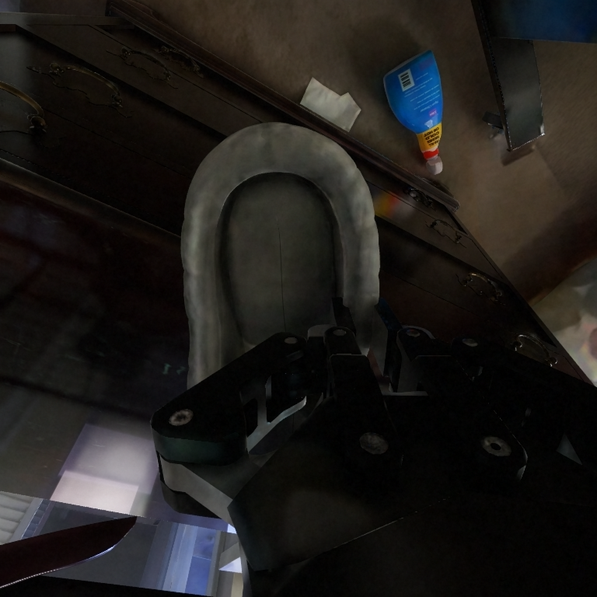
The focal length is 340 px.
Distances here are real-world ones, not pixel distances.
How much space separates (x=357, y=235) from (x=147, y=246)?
0.467ft

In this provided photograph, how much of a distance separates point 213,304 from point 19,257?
16.1 centimetres

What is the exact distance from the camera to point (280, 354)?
0.11 metres

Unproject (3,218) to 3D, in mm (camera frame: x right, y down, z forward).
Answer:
(-178, -48, 204)

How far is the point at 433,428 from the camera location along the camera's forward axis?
82mm

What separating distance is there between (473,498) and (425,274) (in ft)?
1.47

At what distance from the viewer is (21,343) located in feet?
0.90

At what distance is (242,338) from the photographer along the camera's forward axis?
19.1cm

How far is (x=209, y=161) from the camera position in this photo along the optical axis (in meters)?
0.13

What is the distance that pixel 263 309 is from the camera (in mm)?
177

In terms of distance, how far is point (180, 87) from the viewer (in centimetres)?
51.1

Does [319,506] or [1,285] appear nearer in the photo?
[319,506]

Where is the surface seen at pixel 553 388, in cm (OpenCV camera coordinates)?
(7.3, 2.6, 9.6)

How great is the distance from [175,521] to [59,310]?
42.9 centimetres

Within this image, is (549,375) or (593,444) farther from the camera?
(549,375)

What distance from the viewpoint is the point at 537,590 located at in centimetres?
3.0

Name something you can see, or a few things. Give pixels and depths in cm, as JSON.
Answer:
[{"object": "clothes hanger", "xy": [72, 552], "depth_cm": 20.6}, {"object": "blue spray bottle", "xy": [418, 75], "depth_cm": 74.8}, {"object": "dresser drawer", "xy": [126, 181], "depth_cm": 26.6}, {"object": "tissue", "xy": [322, 104], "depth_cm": 85.5}]

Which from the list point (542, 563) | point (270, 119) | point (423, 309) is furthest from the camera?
point (270, 119)
